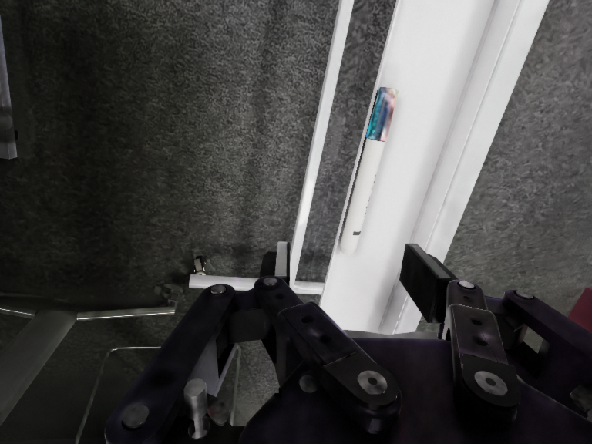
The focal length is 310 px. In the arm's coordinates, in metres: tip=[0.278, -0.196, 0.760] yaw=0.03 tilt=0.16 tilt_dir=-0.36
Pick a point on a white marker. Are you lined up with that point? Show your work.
White marker: pixel (367, 180)
Spot straight below the gripper: (261, 123)
Offset right in the picture: about 0.044 m
Offset up in the picture: about 0.020 m, after correcting for the viewing angle (in raw pixels, the point is below the landing spot)
Picture right, in the arm's axes = (cos(yaw), sin(yaw)) = (cos(0.03), sin(0.03)) = (1.000, 0.030)
Picture up, in the arm's axes = (-sin(yaw), cos(yaw)) = (-0.030, 1.000)
Move = offset right * picture right + offset up * picture up = 0.044 * (1.000, 0.030) + 0.020 * (-0.030, 1.000) = (0.043, 0.021) m
Goal = tip + move = (0.278, -0.196) + (0.043, 0.021) = (0.321, -0.175) m
Distance to move = sqrt(0.043^2 + 0.021^2) = 0.048 m
Lined up (within 0.02 m)? 0.048 >= 0.02, so no
